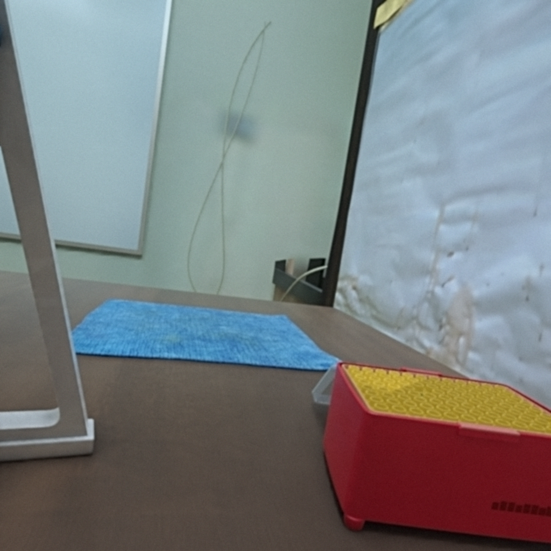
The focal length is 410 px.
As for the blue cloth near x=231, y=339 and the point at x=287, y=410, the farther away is the blue cloth near x=231, y=339.
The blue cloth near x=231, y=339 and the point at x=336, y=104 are 1545 millimeters apart.
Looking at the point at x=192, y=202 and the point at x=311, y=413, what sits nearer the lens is the point at x=311, y=413.
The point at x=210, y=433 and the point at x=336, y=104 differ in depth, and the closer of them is the point at x=210, y=433.
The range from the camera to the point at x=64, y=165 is 1580 millimeters.
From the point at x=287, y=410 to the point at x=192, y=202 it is 1477 millimeters.
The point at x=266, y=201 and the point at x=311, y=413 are 1501 millimeters apart.
